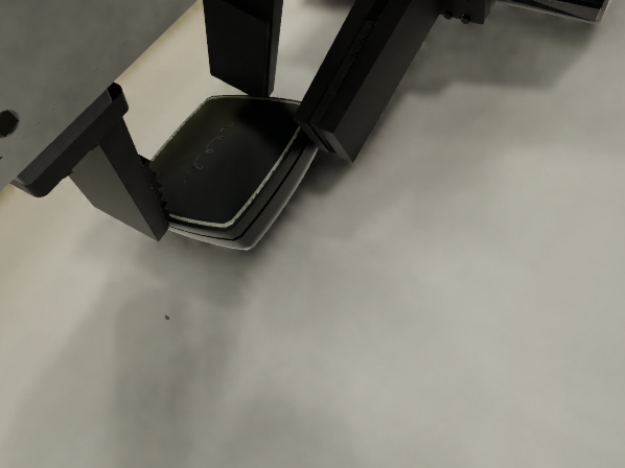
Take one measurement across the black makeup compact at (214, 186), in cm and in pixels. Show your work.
Real span ≈ 7.0 cm
Edge pixels: (180, 235), (278, 98)
Apparent span = √((278 - 180)² + (235 - 98)²) = 168 px
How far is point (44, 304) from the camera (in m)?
0.19
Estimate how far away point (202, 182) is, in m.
0.17
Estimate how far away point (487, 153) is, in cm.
16.5
